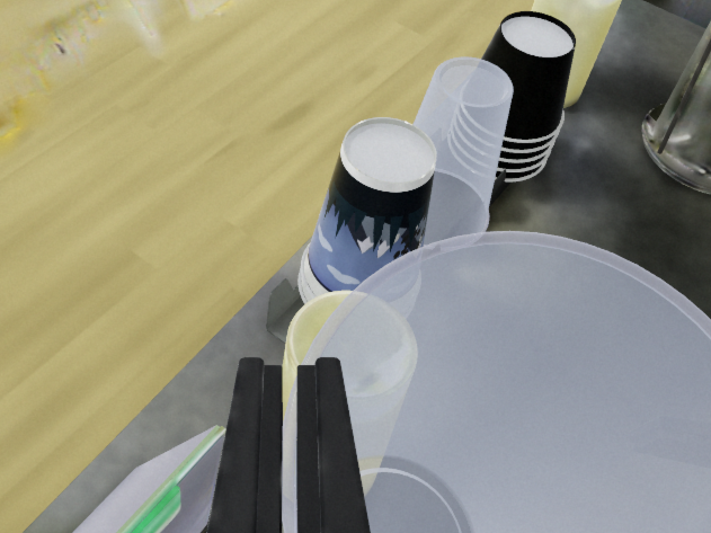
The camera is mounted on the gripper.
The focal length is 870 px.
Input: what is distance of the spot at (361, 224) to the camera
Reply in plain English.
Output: The estimated depth of the spot at (361, 224) from the camera is 56.7 cm.
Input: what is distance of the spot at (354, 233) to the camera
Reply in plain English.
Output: The estimated depth of the spot at (354, 233) from the camera is 57.4 cm.
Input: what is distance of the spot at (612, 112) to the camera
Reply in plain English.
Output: The estimated depth of the spot at (612, 112) from the camera is 87.3 cm.
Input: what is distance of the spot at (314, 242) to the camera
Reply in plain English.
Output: The estimated depth of the spot at (314, 242) from the camera is 61.9 cm.
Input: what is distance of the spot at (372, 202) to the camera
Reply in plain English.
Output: The estimated depth of the spot at (372, 202) from the camera is 55.1 cm.
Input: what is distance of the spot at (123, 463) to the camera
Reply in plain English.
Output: The estimated depth of the spot at (123, 463) from the camera is 57.6 cm.
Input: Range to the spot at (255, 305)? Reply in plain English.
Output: The spot at (255, 305) appears at a camera distance of 66.9 cm.
